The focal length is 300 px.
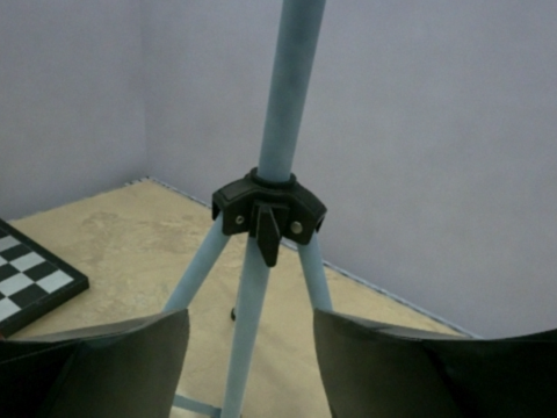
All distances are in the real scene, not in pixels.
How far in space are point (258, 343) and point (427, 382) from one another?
41.0cm

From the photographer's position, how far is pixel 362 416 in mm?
66

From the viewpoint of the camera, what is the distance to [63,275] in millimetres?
421

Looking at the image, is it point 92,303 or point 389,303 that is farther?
point 389,303

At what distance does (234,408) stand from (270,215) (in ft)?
0.72

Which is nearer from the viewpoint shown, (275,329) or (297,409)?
(297,409)

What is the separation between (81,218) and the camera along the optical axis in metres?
0.59

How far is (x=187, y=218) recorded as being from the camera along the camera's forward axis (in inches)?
25.88

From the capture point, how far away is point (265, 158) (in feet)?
0.52

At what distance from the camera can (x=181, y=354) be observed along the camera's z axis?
3.88 inches

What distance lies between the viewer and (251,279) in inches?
7.63

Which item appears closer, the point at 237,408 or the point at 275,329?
the point at 237,408

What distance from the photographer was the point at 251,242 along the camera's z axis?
18.3 centimetres

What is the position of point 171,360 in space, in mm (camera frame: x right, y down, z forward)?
(-33, 46, 88)

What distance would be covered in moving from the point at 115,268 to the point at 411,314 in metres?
0.51

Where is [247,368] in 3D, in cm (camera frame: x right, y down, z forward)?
(-2.6, 13.1, 24.2)

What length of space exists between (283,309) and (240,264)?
12.5 centimetres
